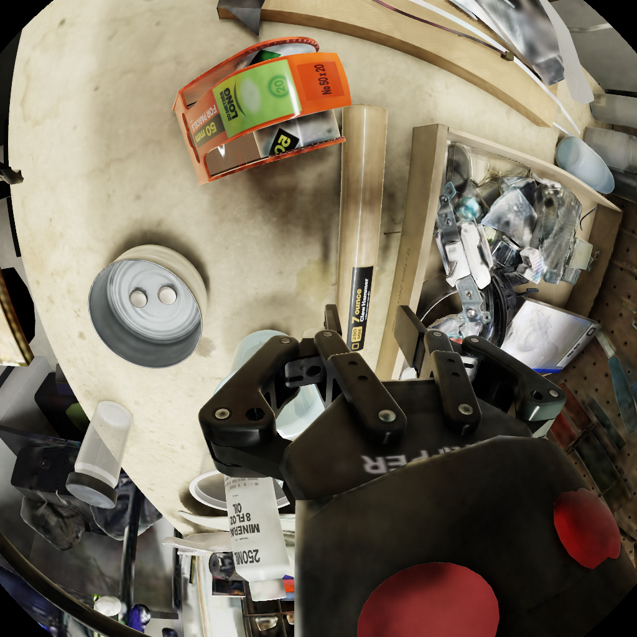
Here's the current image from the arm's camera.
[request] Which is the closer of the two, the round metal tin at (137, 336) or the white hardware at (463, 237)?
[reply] the white hardware
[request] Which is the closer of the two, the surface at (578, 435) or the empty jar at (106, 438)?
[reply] the empty jar at (106, 438)
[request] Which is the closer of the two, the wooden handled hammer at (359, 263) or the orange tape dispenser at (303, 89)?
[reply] the orange tape dispenser
